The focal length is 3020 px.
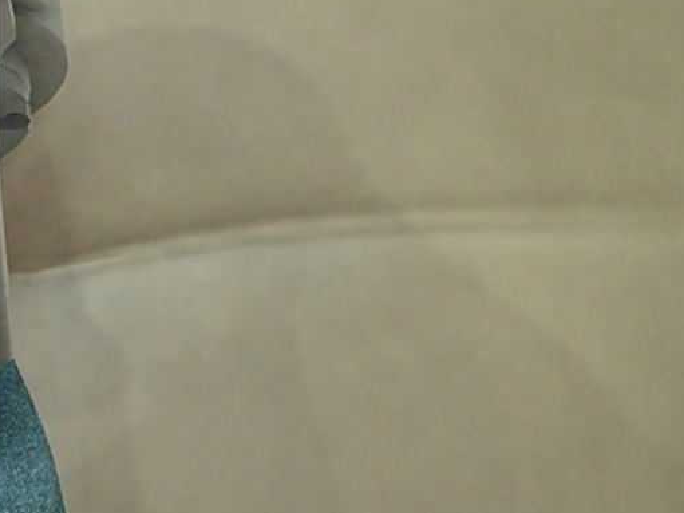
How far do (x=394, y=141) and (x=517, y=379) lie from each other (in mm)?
96

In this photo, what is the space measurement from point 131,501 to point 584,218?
7.48 inches

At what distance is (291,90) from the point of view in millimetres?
1048

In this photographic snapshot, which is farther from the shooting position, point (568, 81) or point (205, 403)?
point (568, 81)

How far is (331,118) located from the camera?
1.044 meters

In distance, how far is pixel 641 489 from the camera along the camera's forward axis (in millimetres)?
1003

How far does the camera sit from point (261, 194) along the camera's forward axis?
1.031 metres

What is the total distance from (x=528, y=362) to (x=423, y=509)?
0.067m

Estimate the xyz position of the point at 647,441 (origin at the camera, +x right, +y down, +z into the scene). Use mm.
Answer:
(102, 62, 1012)

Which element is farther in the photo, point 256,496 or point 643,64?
point 643,64

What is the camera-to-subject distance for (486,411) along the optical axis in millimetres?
1003

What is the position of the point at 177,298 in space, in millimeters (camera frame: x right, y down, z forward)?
(-55, 14, 1014)

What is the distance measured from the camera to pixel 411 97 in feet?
3.453

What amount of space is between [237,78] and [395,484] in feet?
0.521

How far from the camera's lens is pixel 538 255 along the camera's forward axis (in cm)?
103.5

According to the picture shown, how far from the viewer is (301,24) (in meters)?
1.059

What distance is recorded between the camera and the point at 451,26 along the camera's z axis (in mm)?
1068

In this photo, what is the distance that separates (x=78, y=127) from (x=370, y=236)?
108mm

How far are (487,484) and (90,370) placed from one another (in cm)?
13.7

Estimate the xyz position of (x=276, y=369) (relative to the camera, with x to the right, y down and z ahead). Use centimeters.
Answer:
(-2.2, 3.7, 100.2)
